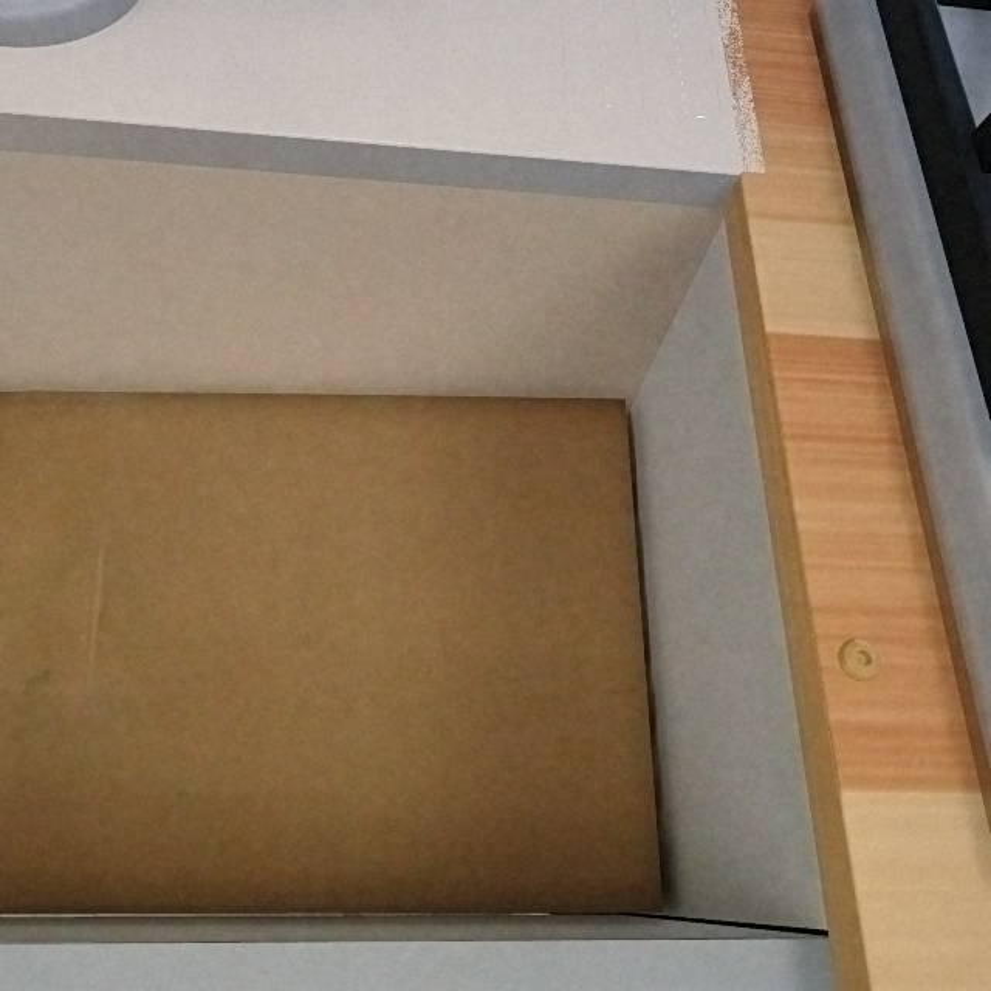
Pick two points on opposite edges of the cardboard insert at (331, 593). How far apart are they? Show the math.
True span: about 14.7 cm
Endpoints: (331, 395), (331, 913)
Span in the image = 913 - 395 = 518 px
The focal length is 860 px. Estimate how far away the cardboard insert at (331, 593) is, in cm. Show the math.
Distance = focal length * true span / span in the image = 860 * 14.7 / 518 = 24.4 cm
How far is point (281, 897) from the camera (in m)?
0.212
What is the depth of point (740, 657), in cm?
17.9
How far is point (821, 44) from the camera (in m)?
0.206
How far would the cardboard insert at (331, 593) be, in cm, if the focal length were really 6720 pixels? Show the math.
Distance = focal length * true span / span in the image = 6720 * 14.7 / 518 = 190.7 cm
